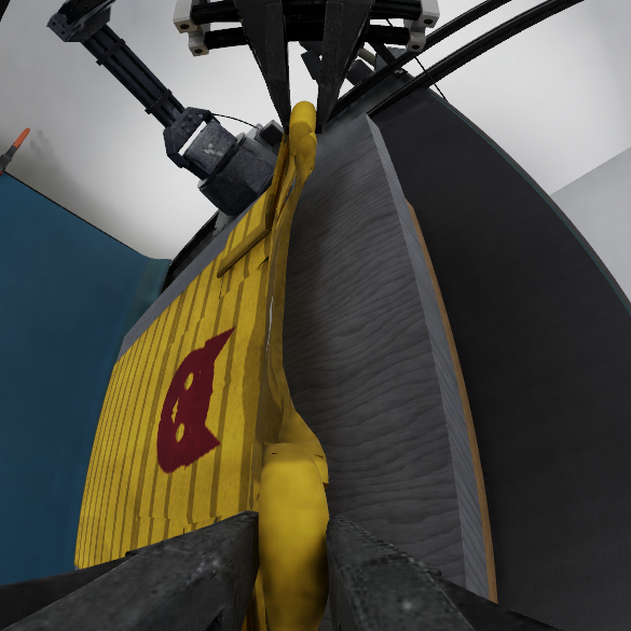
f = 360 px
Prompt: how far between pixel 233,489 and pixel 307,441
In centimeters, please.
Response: Around 9.6 cm.

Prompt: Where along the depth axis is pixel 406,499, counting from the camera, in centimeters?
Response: Around 9.9 cm.

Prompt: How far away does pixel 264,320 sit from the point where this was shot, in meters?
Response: Around 0.198 m.

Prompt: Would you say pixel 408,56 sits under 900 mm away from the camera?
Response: Yep.

